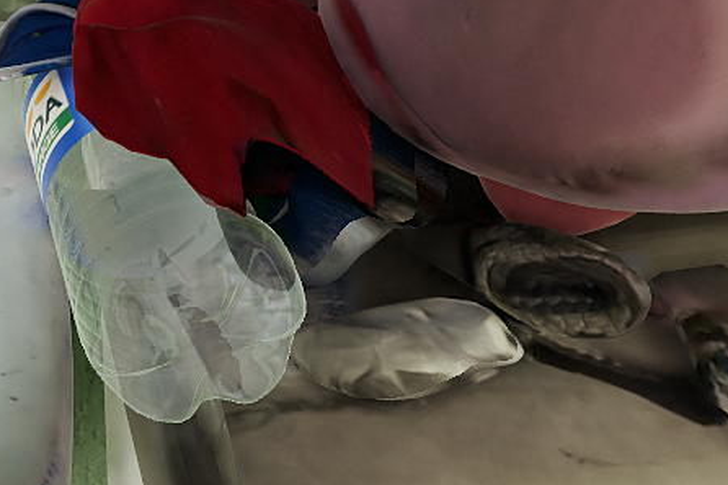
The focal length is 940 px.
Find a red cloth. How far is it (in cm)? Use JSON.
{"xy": [278, 80], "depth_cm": 37.3}
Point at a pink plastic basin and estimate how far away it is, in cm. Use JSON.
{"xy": [640, 53], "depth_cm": 33.9}
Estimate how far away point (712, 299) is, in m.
0.489
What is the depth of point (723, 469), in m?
0.450
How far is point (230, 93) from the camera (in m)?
0.357
